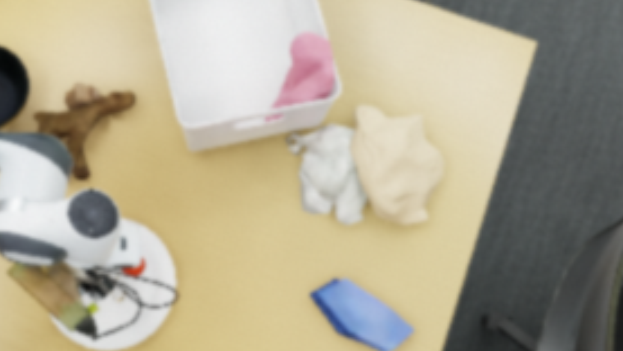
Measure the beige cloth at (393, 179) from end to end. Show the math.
True size ~ 19.0 cm
Edge pixels: (388, 220), (401, 117)
Apparent size = sqrt((401 - 388)**2 + (220 - 117)**2) = 104 px
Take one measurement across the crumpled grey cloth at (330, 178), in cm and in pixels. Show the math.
True size ~ 17.0 cm
Edge pixels: (319, 130), (340, 222)
Apparent size = sqrt((340 - 319)**2 + (222 - 130)**2) = 94 px
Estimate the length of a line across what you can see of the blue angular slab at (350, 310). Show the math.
True size ~ 16.7 cm
Edge pixels: (317, 288), (400, 344)
Apparent size = sqrt((400 - 317)**2 + (344 - 288)**2) = 100 px
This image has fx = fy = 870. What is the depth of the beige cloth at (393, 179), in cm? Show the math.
Depth = focal length * true size / apparent size = 870 * 19.0 / 104 = 158.9 cm
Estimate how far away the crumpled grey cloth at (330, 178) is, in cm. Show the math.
Depth = focal length * true size / apparent size = 870 * 17.0 / 94 = 157.3 cm
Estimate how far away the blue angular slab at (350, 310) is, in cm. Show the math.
Depth = focal length * true size / apparent size = 870 * 16.7 / 100 = 145.3 cm
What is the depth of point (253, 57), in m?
1.65
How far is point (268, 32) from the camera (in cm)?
166.3
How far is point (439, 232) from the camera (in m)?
1.55
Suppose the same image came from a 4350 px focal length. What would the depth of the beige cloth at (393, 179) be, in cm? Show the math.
Depth = focal length * true size / apparent size = 4350 * 19.0 / 104 = 794.7 cm
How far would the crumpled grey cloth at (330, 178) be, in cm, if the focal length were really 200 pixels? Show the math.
Depth = focal length * true size / apparent size = 200 * 17.0 / 94 = 36.2 cm
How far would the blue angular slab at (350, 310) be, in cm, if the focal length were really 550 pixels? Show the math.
Depth = focal length * true size / apparent size = 550 * 16.7 / 100 = 91.8 cm
